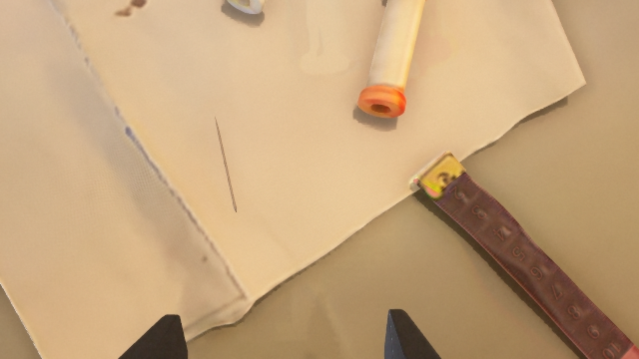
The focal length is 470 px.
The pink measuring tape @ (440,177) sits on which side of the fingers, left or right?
Right, as far as I can tell.
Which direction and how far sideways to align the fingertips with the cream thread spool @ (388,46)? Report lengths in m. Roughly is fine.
Around 0.03 m right.
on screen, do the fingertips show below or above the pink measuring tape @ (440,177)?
In the image, the fingertips are below the pink measuring tape @ (440,177).
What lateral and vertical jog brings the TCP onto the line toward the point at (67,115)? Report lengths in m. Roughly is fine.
Just 0.09 m left and 0.01 m up.
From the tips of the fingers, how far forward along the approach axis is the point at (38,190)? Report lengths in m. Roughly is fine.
Estimated 0.08 m.
